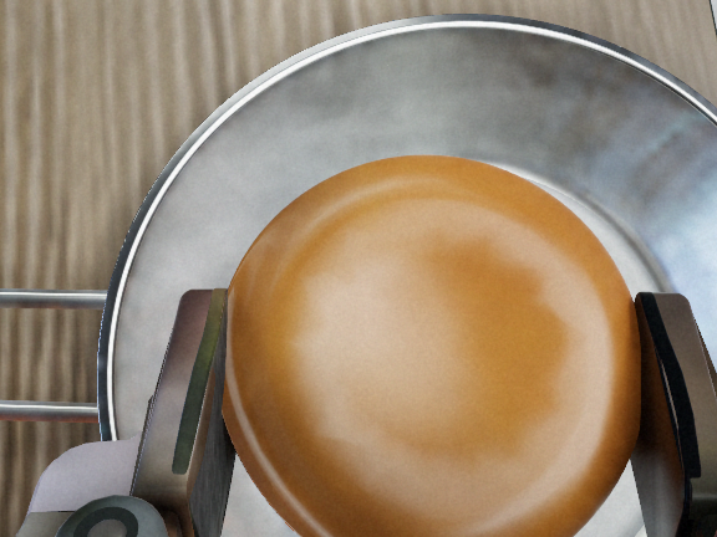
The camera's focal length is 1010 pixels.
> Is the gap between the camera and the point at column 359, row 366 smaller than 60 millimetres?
No
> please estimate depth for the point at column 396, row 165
Depth: 14.8 centimetres.
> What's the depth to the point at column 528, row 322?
The point at column 528, row 322 sits about 14.0 centimetres away.
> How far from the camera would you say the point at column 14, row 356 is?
About 20.1 centimetres from the camera.
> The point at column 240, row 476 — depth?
Approximately 19.2 centimetres.
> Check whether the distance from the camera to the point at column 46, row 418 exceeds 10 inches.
No
